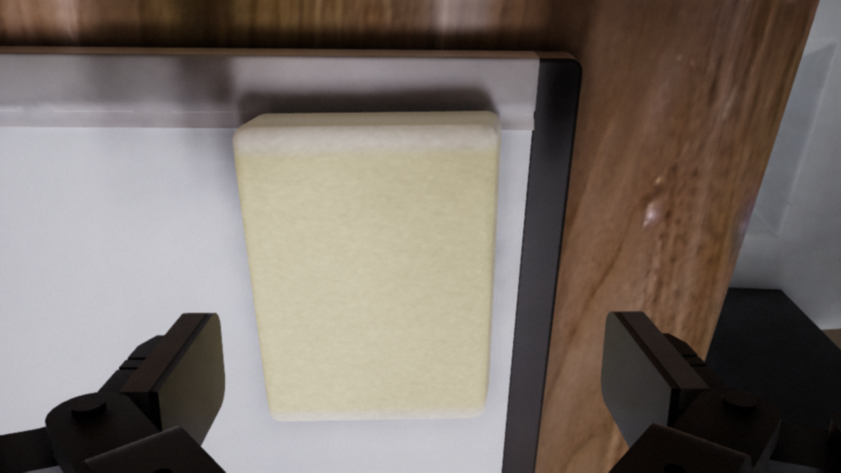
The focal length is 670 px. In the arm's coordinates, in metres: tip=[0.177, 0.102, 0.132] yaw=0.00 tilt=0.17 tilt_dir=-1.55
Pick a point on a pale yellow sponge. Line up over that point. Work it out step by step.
Pale yellow sponge: pixel (327, 241)
Going straight down, the gripper lands at: (411, 253)
Offset right in the image ≈ -0.025 m
Offset up in the image ≈ 0.004 m
Image right, in the arm's axes = (cos(yaw), sin(yaw)) = (cos(0.00), sin(0.00)) = (1.000, 0.000)
Image up, in the arm's axes = (-sin(yaw), cos(yaw)) = (0.000, 1.000)
Move = offset right × image right + offset up × image up = -0.025 × (1.000, 0.000) + 0.004 × (0.000, 1.000) = (-0.025, 0.004) m
Target = tip + move = (0.177, 0.102) + (-0.025, 0.004) = (0.152, 0.106) m
Distance to move = √((-0.025)² + 0.004²) = 0.025 m
Lined up before moving (within 0.02 m)? 0.025 ≥ 0.02, so no
